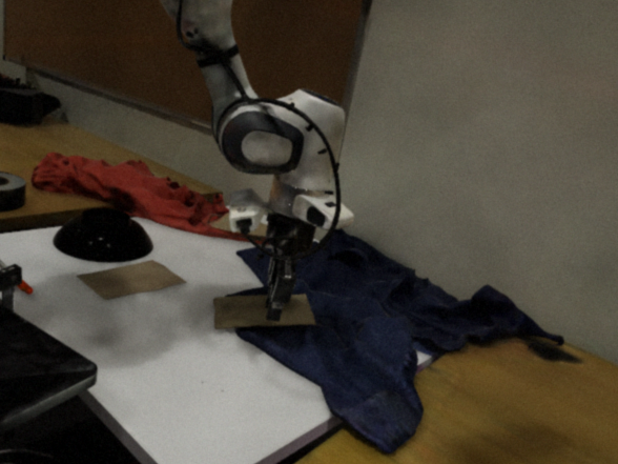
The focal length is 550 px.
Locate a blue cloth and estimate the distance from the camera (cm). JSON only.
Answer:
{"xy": [366, 378], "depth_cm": 83.7}

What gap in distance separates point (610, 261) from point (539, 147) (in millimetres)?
252

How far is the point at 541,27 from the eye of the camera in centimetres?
107.2

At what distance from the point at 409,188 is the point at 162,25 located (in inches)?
38.41

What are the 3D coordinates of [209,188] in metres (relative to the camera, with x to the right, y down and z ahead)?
(-0.301, -0.130, 1.663)

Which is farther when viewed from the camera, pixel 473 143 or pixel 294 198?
pixel 473 143

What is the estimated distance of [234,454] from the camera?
65.6cm

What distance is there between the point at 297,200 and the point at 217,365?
0.273 metres

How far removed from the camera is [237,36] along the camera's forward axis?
1533mm

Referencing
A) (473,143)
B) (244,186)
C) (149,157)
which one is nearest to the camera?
(473,143)

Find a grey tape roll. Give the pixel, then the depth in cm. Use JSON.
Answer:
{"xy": [9, 196], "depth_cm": 118.8}

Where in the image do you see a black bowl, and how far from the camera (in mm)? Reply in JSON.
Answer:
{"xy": [98, 235], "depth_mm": 1069}

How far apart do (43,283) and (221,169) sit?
2.610ft

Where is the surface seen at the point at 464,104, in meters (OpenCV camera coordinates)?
(0.328, -0.269, 1.184)

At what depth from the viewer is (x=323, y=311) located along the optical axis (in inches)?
40.73

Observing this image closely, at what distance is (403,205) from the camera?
4.285 feet

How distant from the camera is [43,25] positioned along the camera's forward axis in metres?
2.137

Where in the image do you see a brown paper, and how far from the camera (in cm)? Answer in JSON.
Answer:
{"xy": [101, 281], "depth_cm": 98.3}

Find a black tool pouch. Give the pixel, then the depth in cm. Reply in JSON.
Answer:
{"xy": [21, 100], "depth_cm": 188.4}

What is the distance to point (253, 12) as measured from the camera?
58.42 inches

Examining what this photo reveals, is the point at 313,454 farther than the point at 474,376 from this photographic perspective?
No

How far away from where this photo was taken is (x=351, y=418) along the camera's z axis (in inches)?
28.48

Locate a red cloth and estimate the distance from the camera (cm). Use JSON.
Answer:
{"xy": [134, 180], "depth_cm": 134.3}
